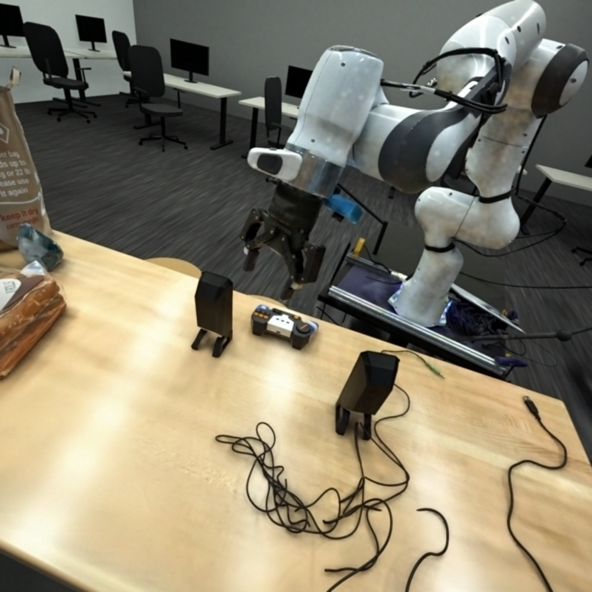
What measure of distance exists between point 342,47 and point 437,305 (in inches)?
30.48

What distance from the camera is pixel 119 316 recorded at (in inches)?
28.61

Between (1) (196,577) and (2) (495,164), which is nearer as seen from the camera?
(1) (196,577)

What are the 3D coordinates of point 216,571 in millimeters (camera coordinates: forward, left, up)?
(415, 97, -339)

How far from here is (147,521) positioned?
444 millimetres

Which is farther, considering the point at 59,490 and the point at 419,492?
the point at 419,492

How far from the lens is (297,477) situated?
1.715 feet

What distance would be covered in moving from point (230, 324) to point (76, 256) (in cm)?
49.0

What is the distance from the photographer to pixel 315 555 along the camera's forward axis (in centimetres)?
44.6

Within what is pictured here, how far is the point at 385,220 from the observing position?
1.328 metres

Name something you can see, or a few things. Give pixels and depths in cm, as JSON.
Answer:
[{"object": "black cable", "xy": [379, 553], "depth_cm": 37.4}, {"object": "small crumpled packet", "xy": [45, 247], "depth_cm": 78.0}]

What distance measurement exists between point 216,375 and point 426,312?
66.0 centimetres

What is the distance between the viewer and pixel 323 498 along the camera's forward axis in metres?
0.505

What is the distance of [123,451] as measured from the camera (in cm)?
50.8

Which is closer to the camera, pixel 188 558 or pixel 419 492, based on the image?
pixel 188 558

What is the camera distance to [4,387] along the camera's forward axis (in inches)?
21.84

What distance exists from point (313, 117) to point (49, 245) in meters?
0.713

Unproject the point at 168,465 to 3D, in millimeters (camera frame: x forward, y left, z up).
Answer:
(503, 191, -253)
